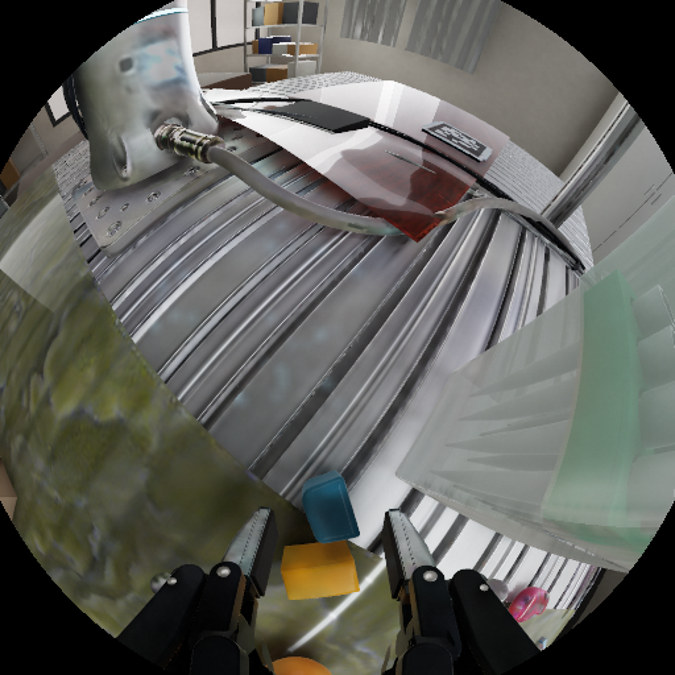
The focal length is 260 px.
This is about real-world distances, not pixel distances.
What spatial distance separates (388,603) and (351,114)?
499 millimetres

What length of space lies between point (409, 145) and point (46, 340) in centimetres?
45.9

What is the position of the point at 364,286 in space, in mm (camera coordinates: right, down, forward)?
(18, -34, 171)

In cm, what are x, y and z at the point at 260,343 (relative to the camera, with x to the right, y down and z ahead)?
(-4.6, 0.4, 14.8)

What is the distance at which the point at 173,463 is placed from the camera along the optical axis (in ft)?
0.373

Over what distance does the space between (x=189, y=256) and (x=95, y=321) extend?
0.093 m

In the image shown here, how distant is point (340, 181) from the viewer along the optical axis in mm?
179

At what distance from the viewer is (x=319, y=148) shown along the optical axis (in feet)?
0.666

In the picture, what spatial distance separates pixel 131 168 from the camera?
0.471ft

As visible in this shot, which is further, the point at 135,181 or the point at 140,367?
the point at 135,181

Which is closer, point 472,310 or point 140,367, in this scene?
point 140,367

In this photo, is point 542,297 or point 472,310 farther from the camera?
point 542,297

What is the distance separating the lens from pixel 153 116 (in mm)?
123

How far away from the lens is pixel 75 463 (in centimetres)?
9.6

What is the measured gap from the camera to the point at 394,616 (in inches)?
3.54

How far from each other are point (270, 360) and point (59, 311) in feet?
0.690

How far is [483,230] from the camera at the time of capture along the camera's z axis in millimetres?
219
